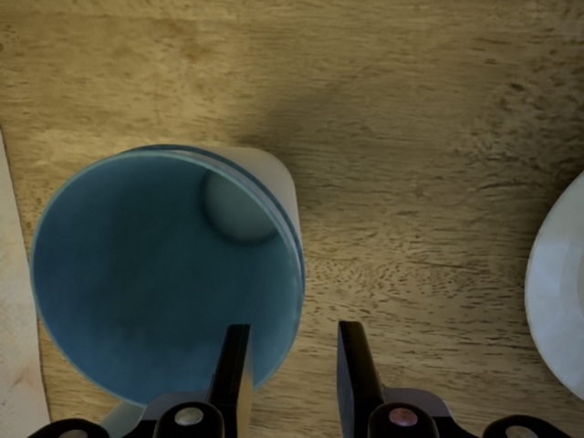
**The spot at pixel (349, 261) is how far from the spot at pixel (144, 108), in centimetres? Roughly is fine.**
15

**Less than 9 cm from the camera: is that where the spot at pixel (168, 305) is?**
No.

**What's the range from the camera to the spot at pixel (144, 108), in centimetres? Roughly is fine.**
29

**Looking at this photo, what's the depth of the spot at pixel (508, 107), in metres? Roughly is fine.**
0.26

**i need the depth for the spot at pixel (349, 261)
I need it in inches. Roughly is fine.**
12

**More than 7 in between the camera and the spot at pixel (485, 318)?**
Yes.

